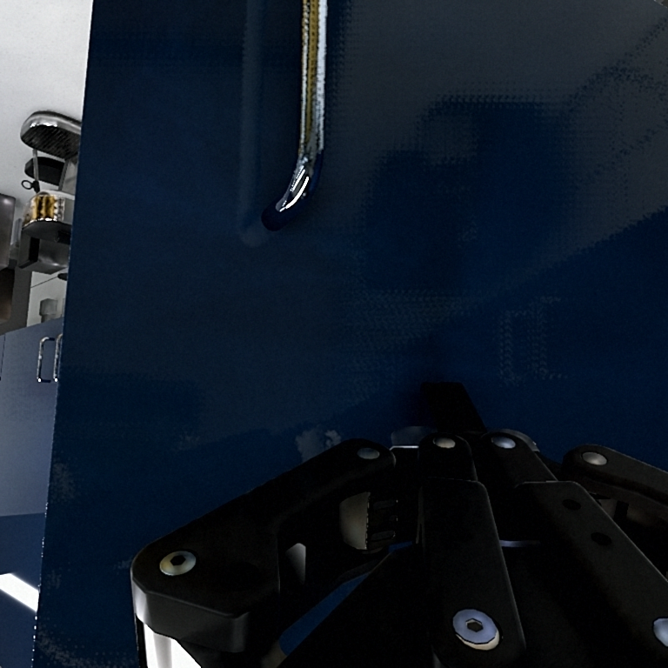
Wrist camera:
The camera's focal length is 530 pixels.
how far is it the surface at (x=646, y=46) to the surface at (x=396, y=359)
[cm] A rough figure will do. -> 21
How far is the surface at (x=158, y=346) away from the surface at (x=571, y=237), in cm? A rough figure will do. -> 17
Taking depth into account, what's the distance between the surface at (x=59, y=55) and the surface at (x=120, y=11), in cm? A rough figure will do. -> 130
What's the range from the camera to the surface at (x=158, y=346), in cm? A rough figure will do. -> 14
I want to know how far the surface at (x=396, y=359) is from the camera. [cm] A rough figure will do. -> 17
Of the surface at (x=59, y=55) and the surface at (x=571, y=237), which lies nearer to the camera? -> surface at (x=571, y=237)
